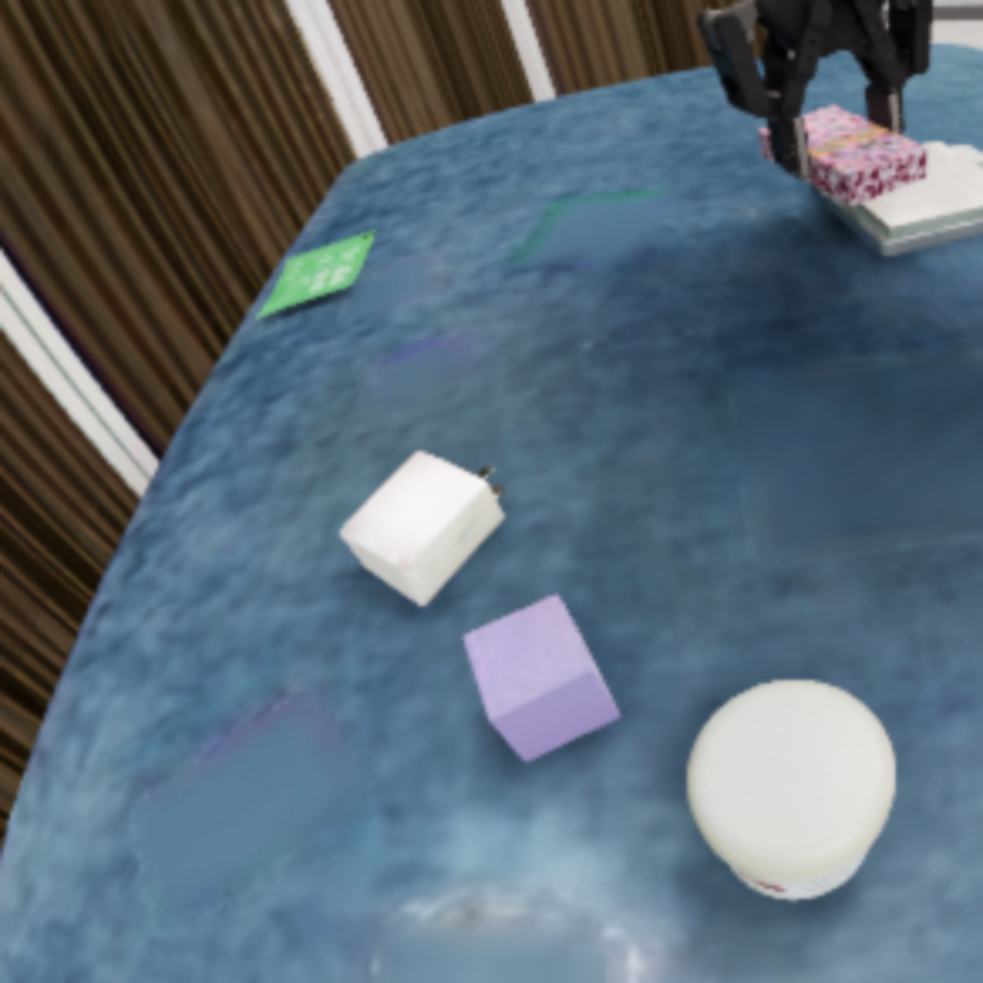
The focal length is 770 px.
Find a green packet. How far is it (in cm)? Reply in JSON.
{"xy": [341, 270], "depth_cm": 56.0}
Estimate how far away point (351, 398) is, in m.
0.44
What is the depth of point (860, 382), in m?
0.34
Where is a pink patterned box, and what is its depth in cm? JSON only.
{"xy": [863, 176], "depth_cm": 34.7}
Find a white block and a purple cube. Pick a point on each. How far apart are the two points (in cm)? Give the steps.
White block: at (452, 523), depth ~ 31.6 cm
Purple cube: at (543, 698), depth ~ 24.3 cm
Offset in the image plane ~ 7.4 cm
Depth offset = 31.6 - 24.3 = 7.3 cm
Distance = sqrt(offset in the image plane**2 + depth offset**2) = sqrt(7.4**2 + 7.3**2) = 10.4 cm
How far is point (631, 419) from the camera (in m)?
0.36
